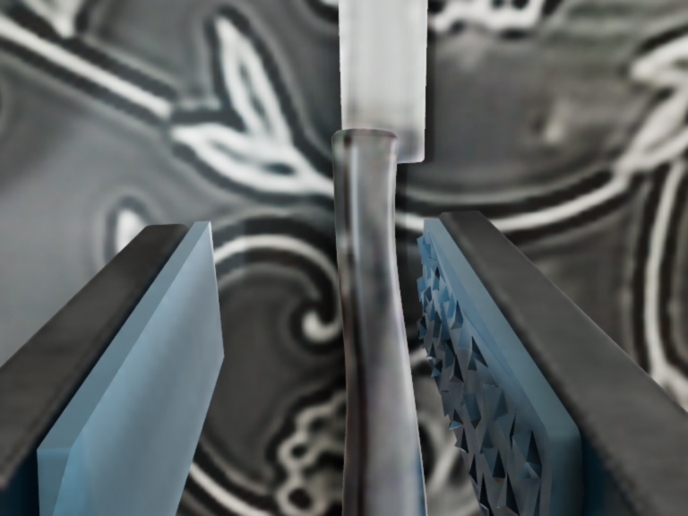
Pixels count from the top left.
Q: Give the two-axis move, ignoring depth, that centers the gripper on the knife at (364, 145). In inches, please.
A: Right by 0.3 in; up by 0.6 in
Q: Need the left-right offset of the spot at (535, 96) wrt the fingertips. In inches, please.
A: Right by 1.5 in
Q: How far is the spot at (535, 96) beyond where the jaws currently end, along the gripper axis? In inches, please.
A: ~1.2 in
